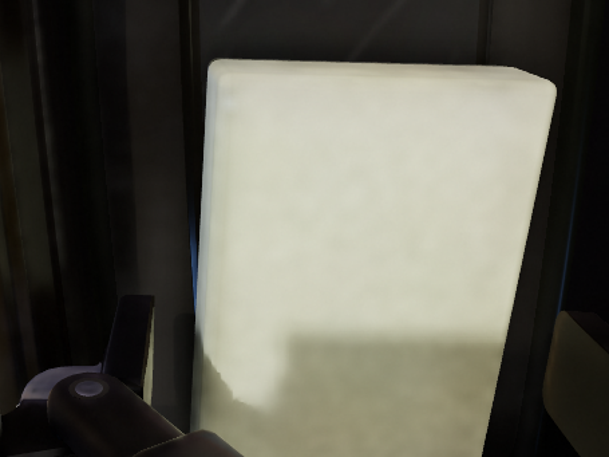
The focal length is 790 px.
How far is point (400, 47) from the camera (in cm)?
16.6
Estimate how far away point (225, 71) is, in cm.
14.6
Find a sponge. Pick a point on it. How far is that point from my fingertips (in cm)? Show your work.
Where the fingertips would meet: at (341, 321), depth ≈ 17.1 cm
Sponge: at (399, 314), depth ≈ 16.4 cm
Ahead = object depth - fingertip depth = 16.4 - 17.1 = -0.7 cm
Right of the fingertips ≈ 1.1 cm
Down from the fingertips ≈ -0.2 cm
Distance = sqrt(ahead^2 + right^2 + down^2) = sqrt((-0.7)^2 + 1.1^2 + (-0.2)^2) = 1.3 cm
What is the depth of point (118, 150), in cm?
17.0
